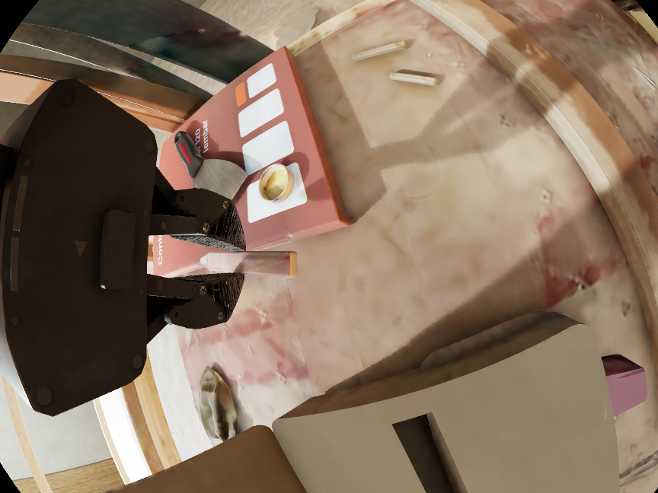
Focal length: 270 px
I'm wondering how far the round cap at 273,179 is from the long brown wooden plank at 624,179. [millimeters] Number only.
310
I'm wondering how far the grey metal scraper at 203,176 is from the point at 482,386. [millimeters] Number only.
358
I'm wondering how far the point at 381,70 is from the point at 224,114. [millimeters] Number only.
216
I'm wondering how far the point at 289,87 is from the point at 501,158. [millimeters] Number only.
234
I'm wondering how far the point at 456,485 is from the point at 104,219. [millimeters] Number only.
279
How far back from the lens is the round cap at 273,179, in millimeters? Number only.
262
